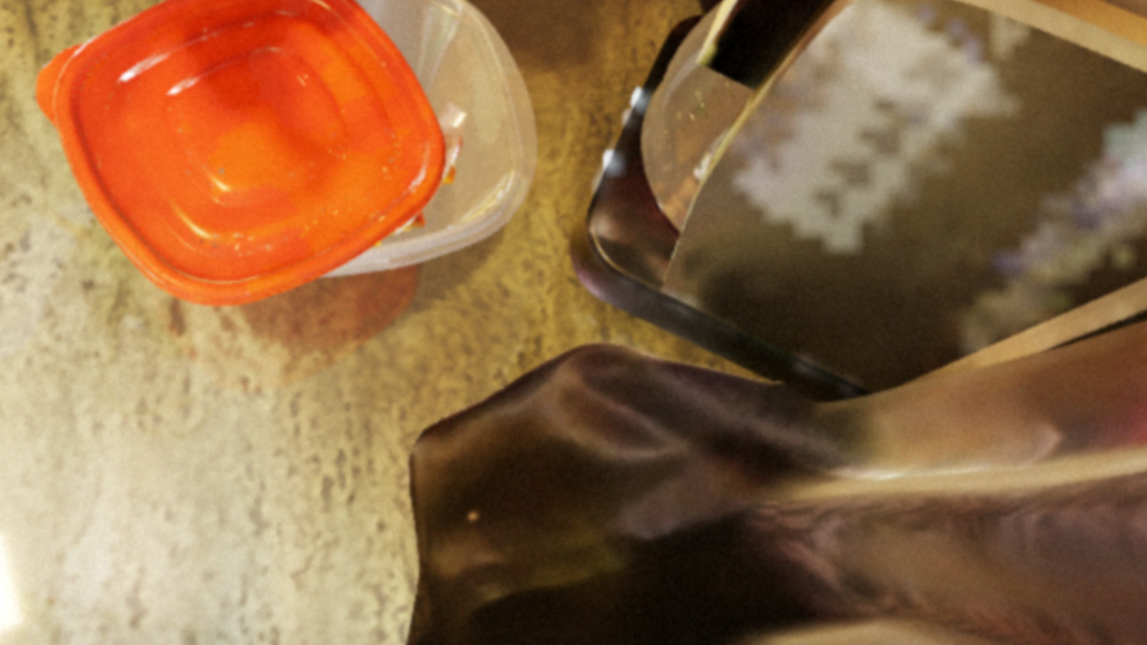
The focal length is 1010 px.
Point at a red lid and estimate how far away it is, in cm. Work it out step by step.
Position in the image: (319, 141)
Opposite edges: (92, 213), (403, 57)
Apparent size = sqrt((403 - 92)^2 + (213 - 57)^2) = 348 px
Actual size: about 15.8 cm
Distance = focal length * actual size / apparent size = 1010 * 15.8 / 348 = 45.9 cm
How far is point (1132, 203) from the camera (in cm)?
34.3
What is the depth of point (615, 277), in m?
0.56
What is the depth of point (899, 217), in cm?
40.3
